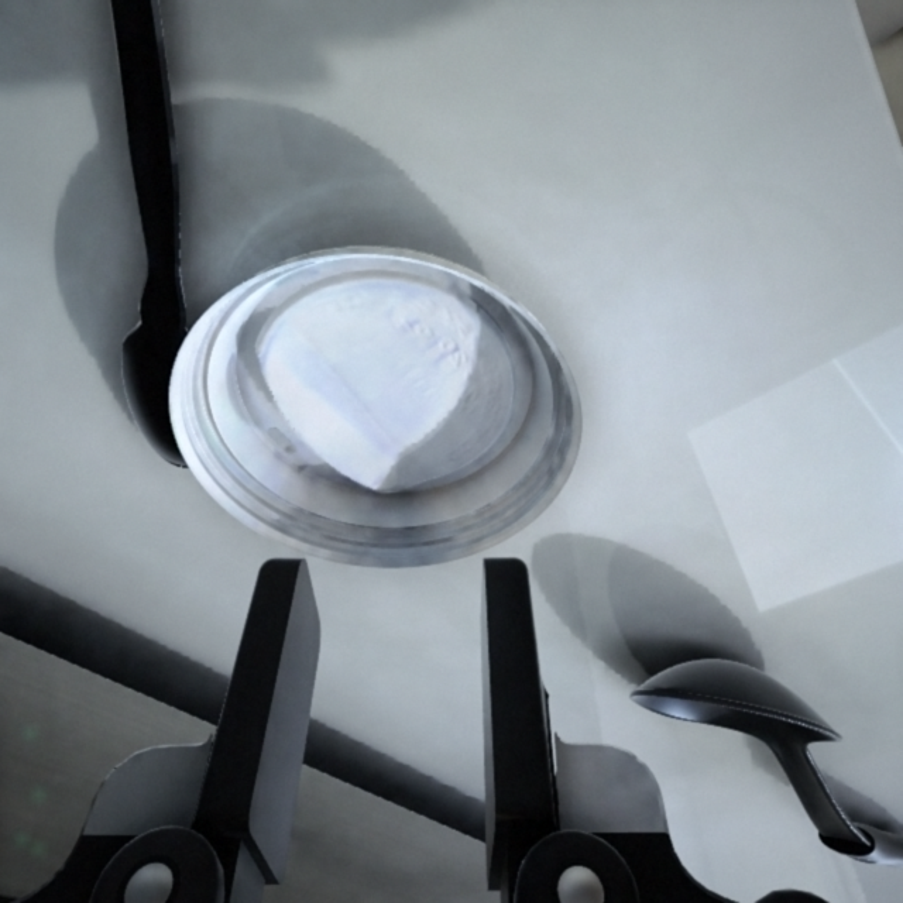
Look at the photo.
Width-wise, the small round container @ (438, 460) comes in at 0.09 m.
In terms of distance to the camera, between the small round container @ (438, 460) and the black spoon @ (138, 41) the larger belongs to the small round container.
